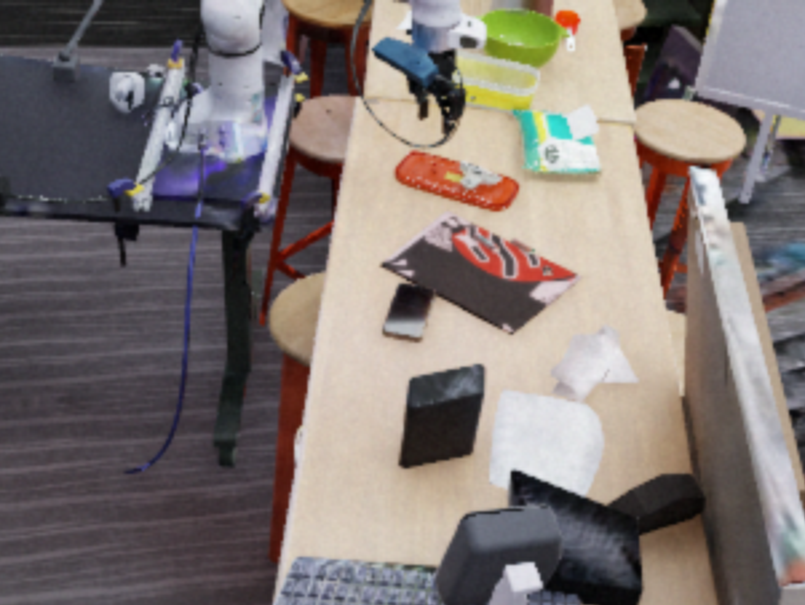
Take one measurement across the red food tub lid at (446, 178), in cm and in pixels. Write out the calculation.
Real span ≈ 24.2 cm
Opposite edges: (399, 164), (515, 199)
Apparent span = √((515 − 399)² + (199 − 164)²) = 121 px
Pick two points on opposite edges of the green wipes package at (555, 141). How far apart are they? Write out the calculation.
Real span ≈ 15.0 cm
Opposite edges: (521, 144), (593, 139)
Apparent span = √((593 − 521)² + (144 − 139)²) = 72 px
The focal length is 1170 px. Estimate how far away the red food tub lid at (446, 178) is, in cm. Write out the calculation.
Depth = focal length × real span ÷ apparent span = 1170 × 24.2 ÷ 121 = 234.0 cm
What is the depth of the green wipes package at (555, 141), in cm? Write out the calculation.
Depth = focal length × real span ÷ apparent span = 1170 × 15.0 ÷ 72 = 243.8 cm
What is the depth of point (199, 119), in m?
2.51
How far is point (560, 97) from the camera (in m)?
2.60
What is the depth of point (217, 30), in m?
2.30
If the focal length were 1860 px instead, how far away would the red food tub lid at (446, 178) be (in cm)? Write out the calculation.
Depth = focal length × real span ÷ apparent span = 1860 × 24.2 ÷ 121 = 372.0 cm
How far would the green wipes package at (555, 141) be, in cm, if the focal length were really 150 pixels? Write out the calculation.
Depth = focal length × real span ÷ apparent span = 150 × 15.0 ÷ 72 = 31.2 cm
